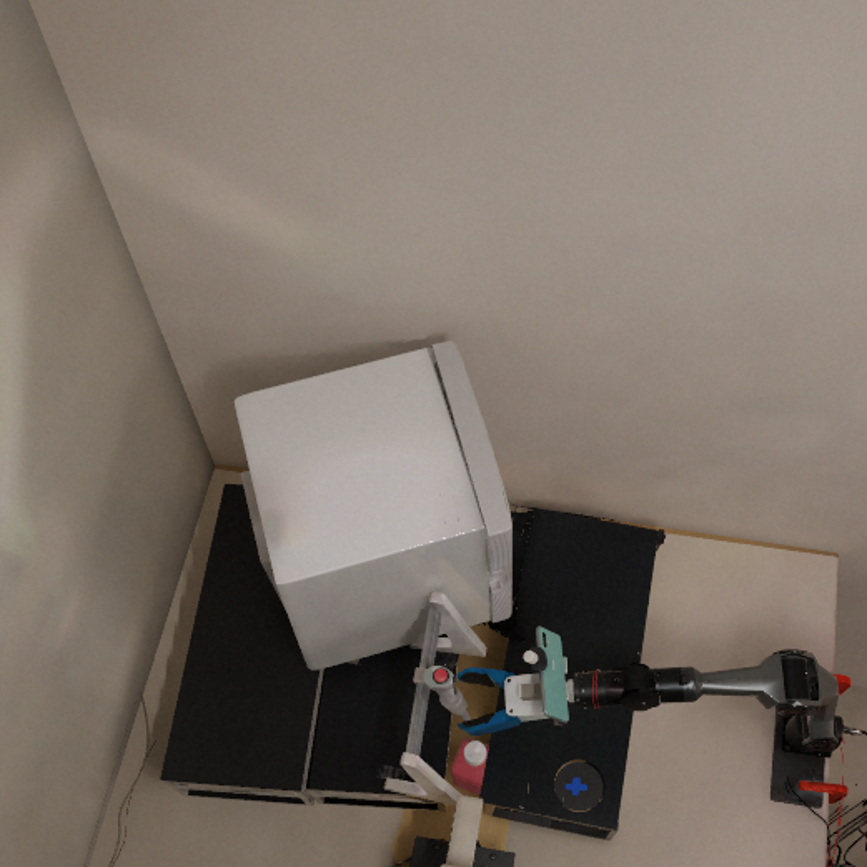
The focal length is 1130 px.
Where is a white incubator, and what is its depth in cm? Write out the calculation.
Position in the image: (395, 460)
Edges: (254, 539), (500, 474)
Apparent size = sqrt((500 - 254)^2 + (539 - 474)^2) = 254 px
Physical size ≈ 41.2 cm
Depth = focal length * physical size / apparent size = 1130 * 41.2 / 254 = 183.3 cm
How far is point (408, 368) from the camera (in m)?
1.835
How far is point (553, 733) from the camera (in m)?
2.058
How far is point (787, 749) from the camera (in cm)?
218.0
